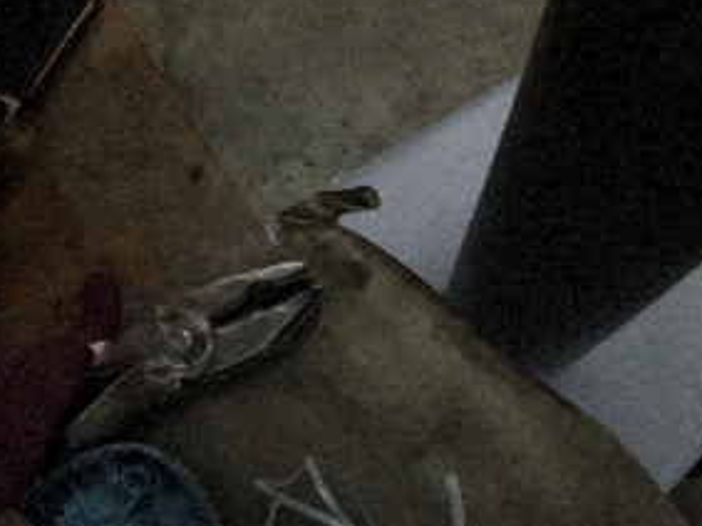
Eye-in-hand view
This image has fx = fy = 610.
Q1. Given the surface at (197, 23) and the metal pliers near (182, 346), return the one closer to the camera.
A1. Comparing the surface at (197, 23) and the metal pliers near (182, 346), the smaller distance from the camera belongs to the metal pliers near (182, 346).

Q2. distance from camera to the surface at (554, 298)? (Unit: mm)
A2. From the viewpoint of this photo, the surface at (554, 298) is 306 millimetres away.

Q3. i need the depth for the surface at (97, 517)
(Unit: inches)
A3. The distance from the camera to the surface at (97, 517) is 9.8 inches.

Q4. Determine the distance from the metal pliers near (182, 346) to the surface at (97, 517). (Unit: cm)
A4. distance from the metal pliers near (182, 346) to the surface at (97, 517) is roughly 9.1 centimetres

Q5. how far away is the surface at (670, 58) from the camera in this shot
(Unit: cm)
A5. The distance from the camera to the surface at (670, 58) is 14.9 centimetres.

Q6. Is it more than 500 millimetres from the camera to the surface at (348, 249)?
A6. No

